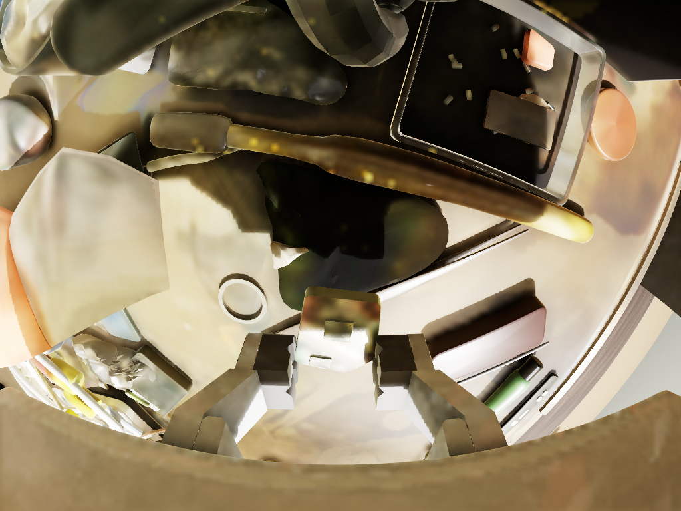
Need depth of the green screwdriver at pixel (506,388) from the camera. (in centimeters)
14.2
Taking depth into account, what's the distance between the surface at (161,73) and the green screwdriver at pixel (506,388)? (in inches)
8.9
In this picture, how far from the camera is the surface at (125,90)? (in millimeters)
104
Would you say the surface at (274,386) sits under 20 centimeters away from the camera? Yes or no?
Yes
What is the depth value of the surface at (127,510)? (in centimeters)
3.1
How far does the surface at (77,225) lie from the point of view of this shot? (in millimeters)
63
